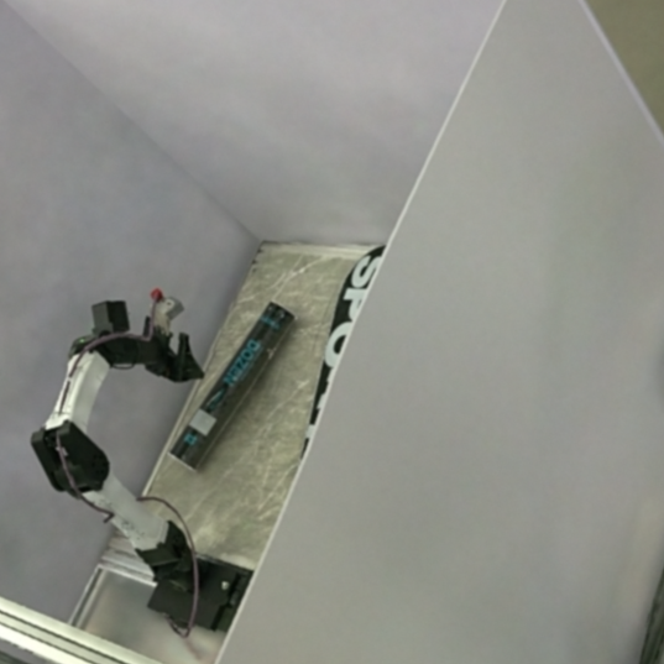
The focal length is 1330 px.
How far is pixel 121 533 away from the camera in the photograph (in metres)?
2.85

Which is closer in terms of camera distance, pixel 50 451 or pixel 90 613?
pixel 50 451

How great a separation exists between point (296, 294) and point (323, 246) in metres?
0.13

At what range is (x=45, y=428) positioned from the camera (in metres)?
2.40

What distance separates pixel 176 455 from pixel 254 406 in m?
0.19

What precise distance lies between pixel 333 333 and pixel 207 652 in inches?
27.20

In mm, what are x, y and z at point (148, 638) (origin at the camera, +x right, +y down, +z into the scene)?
(-362, 607, 2655)

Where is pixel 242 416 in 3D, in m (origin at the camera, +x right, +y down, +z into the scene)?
(-0.188, 0.178, 2.825)

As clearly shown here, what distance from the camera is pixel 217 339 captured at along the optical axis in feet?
9.80

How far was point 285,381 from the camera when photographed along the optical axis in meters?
2.81

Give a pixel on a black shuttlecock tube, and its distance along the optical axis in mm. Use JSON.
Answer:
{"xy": [250, 362], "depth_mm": 2813}

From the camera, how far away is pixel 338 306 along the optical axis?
9.226 ft

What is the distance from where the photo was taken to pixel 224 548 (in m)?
2.67

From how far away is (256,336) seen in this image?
2823 millimetres

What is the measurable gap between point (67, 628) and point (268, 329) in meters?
1.48

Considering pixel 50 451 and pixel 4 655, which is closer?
pixel 50 451

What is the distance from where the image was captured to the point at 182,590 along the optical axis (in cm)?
263.9
